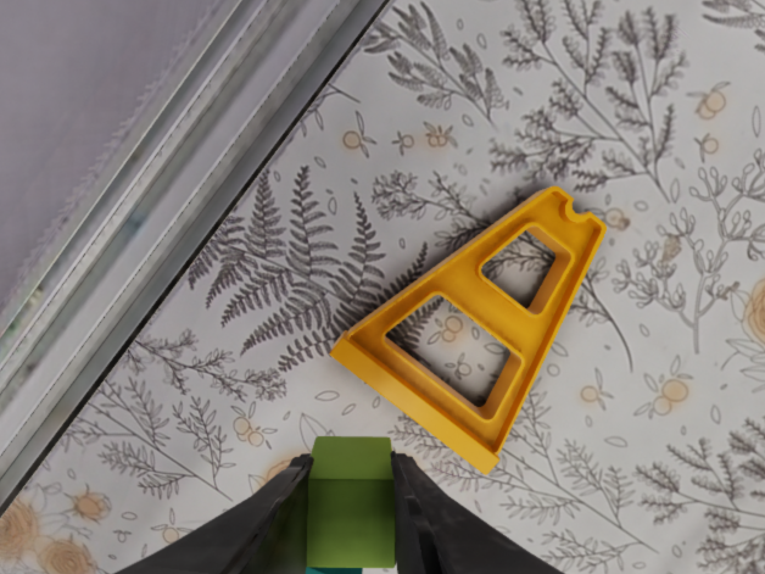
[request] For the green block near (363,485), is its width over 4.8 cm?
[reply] No
